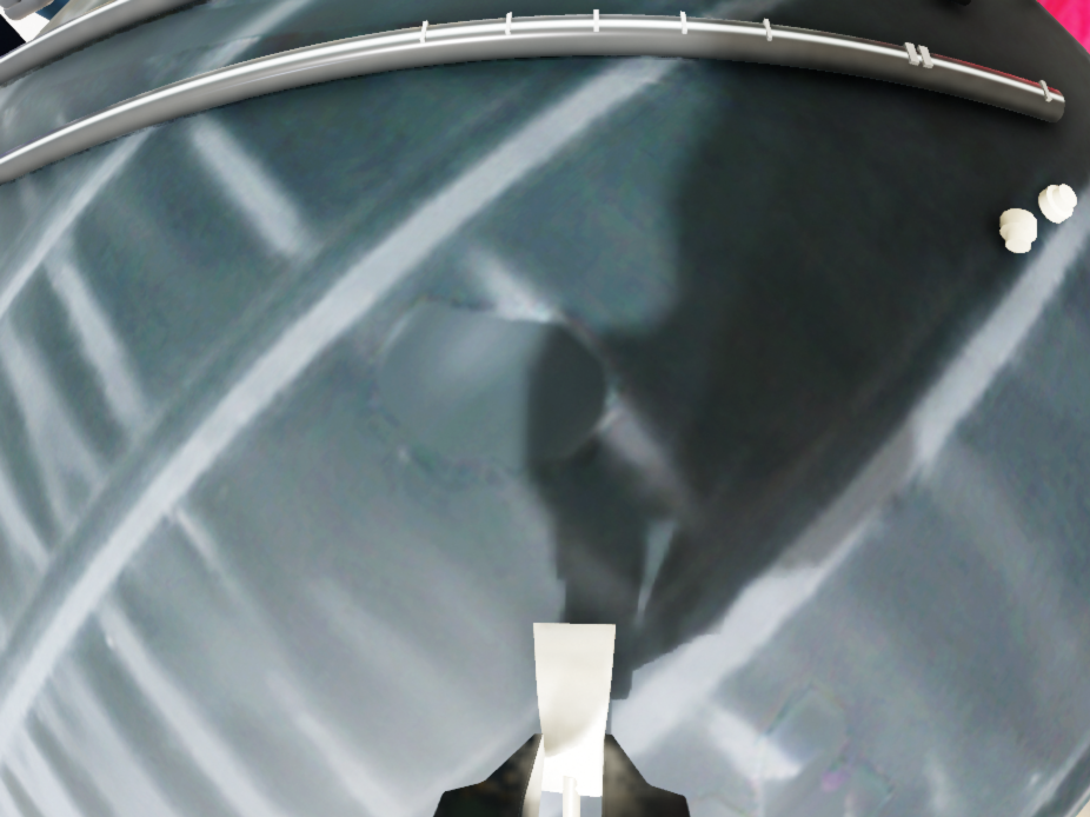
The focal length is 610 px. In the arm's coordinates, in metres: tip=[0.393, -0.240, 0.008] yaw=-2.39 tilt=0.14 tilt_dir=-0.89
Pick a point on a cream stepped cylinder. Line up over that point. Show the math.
Cream stepped cylinder: pixel (1011, 231)
Spot straight below the gripper: (576, 707)
Gap right in the image ~ 0.126 m
Gap up in the image ~ 0.126 m
Image right, in the arm's axes = (cos(yaw), sin(yaw)) = (cos(-2.39), sin(-2.39)) = (-0.731, -0.683)
Image up, in the arm's axes = (-sin(yaw), cos(yaw)) = (0.683, -0.731)
Move = gap right * image right + gap up * image up = 0.126 * (-0.731, -0.683) + 0.126 * (0.683, -0.731) = (-0.006, -0.178) m
New position = tip + move = (0.393, -0.240) + (-0.006, -0.178) = (0.387, -0.418) m
Length of the move = sqrt((-0.006)**2 + (-0.178)**2) = 0.178 m
Lined up to begin with (within 0.02 m)? 0.178 >= 0.02, so no
